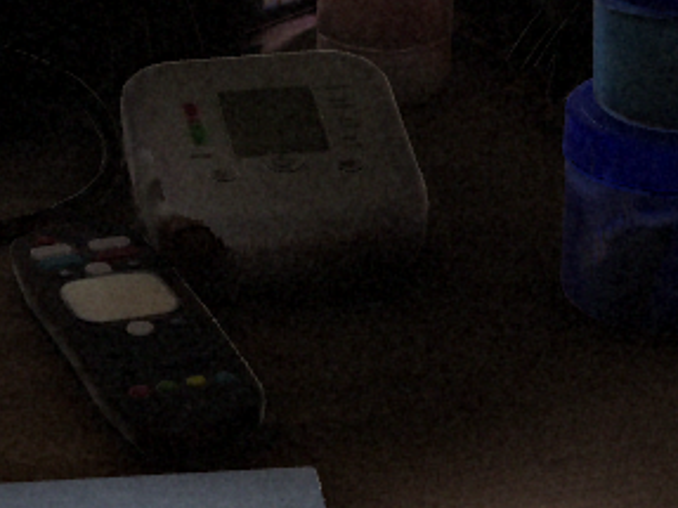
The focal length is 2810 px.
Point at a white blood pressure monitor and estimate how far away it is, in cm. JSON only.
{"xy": [227, 164], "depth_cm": 94.9}
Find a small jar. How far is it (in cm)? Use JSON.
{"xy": [636, 57], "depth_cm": 88.8}
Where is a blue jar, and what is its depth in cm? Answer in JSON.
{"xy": [665, 265], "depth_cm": 91.3}
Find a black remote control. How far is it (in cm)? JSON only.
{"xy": [135, 343], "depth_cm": 87.7}
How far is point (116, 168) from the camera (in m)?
1.009
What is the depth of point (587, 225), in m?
0.921
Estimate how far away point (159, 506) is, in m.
0.785
